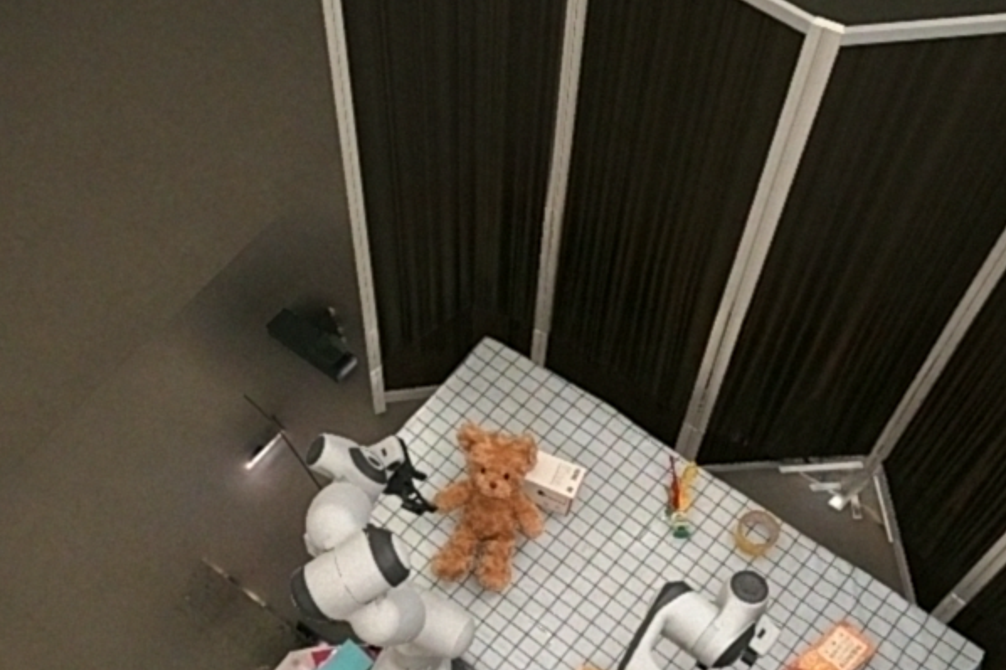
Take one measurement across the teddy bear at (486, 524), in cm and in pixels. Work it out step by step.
Physical size ≈ 32.7 cm
Endpoints: (476, 577), (504, 434)
Size in pixels = √((504 - 476)² + (577 - 434)²) = 146 px
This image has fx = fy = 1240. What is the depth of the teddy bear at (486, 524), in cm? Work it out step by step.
Distance from the camera = focal length × physical size / size in pixels = 1240 × 32.7 / 146 = 277.7 cm
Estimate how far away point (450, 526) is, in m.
2.914
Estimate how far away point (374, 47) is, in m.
2.587
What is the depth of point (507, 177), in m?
3.004
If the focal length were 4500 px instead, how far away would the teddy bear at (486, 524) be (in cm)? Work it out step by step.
Distance from the camera = focal length × physical size / size in pixels = 4500 × 32.7 / 146 = 1007.9 cm
